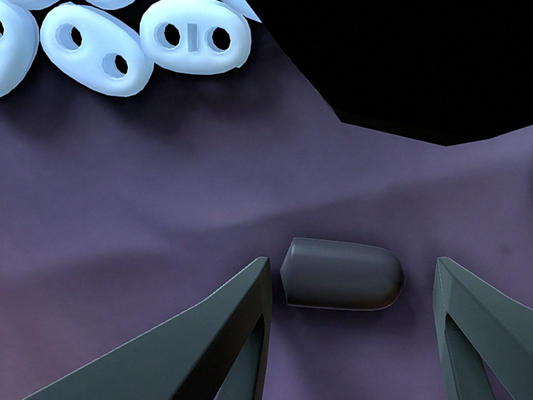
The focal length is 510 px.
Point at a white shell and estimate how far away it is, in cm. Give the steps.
Location: (201, 14)
Edge pixels: (139, 33), (251, 37)
Span in the image = √((251 - 139)² + (37 - 33)²) = 112 px
Physical span ≈ 2.2 cm
Distance from the camera = focal length · physical span / span in the image = 510 · 2.2 / 112 = 10.0 cm
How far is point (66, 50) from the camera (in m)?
0.105
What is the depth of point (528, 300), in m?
0.136
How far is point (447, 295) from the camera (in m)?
0.115
